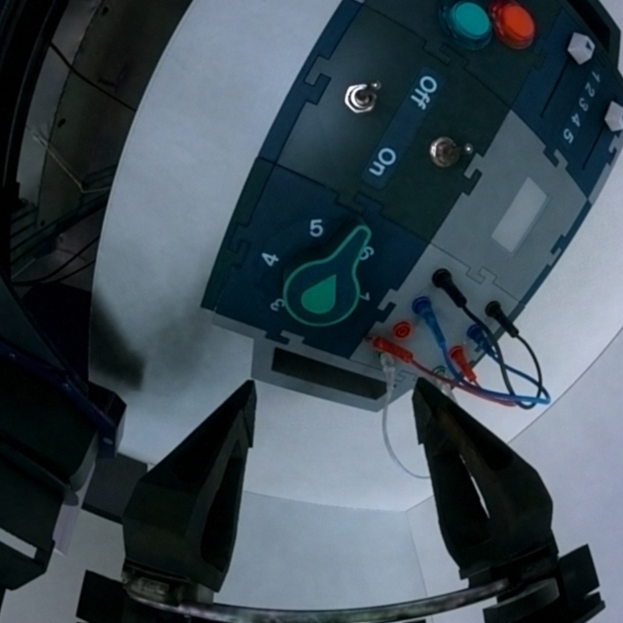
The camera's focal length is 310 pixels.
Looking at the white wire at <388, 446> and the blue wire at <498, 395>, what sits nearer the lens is the blue wire.
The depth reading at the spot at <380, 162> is 14.8 cm.
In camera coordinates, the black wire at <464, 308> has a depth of 15.2 cm.
